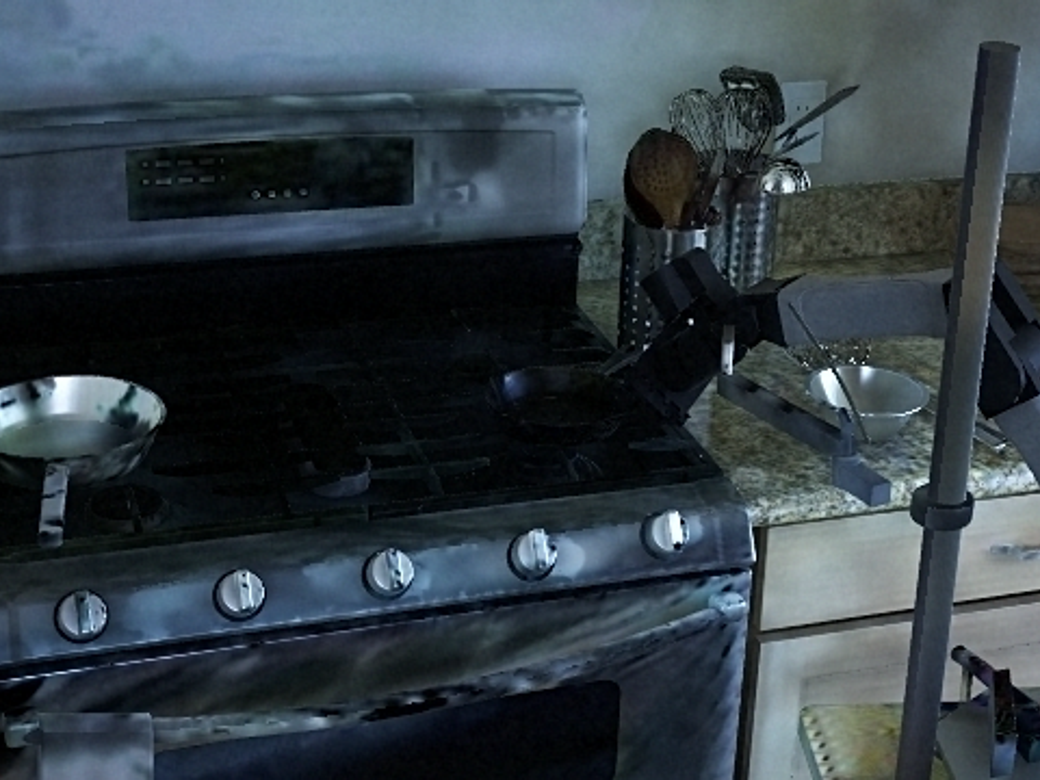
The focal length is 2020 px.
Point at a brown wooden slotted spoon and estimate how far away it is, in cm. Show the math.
Position in the image: (657, 154)
Endpoints: (643, 133), (691, 204)
Size in pixels = √((691 − 643)² + (204 − 133)²) = 86 px
True size ≈ 10.3 cm
Distance = focal length × true size / size in pixels = 2020 × 10.3 / 86 = 241.9 cm
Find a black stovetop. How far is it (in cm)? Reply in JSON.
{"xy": [692, 458], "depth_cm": 213.9}
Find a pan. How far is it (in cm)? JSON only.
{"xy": [29, 440], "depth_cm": 204.2}
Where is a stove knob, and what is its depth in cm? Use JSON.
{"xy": [81, 616], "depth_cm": 179.7}
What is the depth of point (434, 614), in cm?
195.7
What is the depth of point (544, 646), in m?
2.016
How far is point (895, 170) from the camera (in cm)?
278.5
